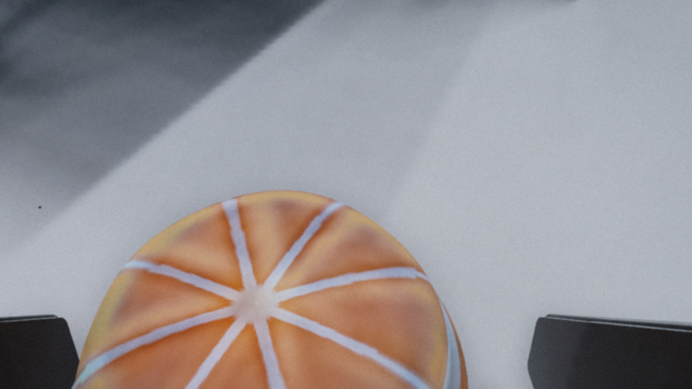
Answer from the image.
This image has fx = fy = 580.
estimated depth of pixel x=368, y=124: 0.161 meters
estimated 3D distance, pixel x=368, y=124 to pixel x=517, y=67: 0.054 meters
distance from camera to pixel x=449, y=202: 0.142 meters
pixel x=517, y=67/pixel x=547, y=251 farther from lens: pixel x=517, y=67
